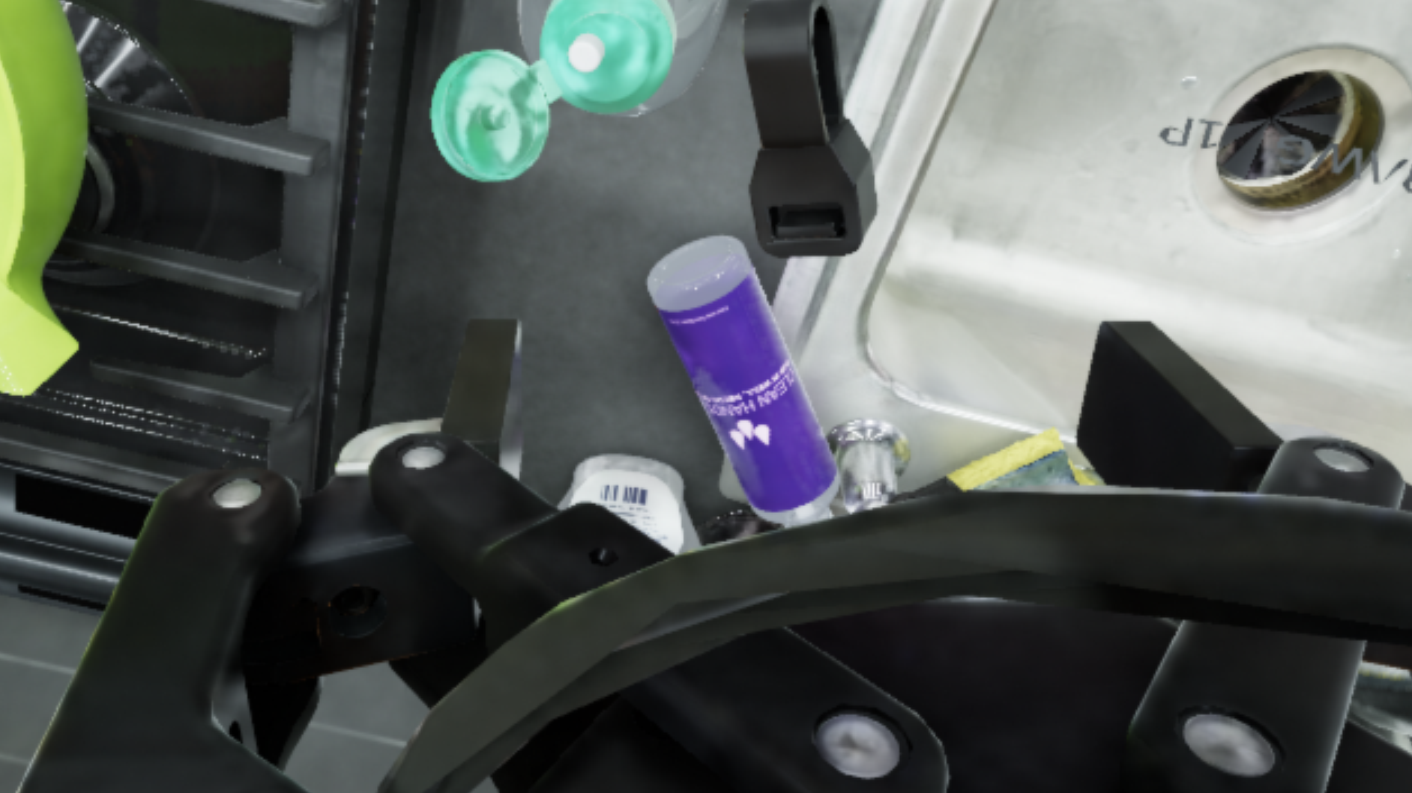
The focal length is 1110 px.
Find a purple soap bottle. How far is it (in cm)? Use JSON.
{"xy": [727, 324], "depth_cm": 48.7}
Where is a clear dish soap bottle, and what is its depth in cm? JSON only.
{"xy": [630, 3], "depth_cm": 24.0}
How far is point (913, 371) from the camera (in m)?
0.573
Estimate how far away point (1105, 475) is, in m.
0.159
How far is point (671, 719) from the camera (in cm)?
8.3
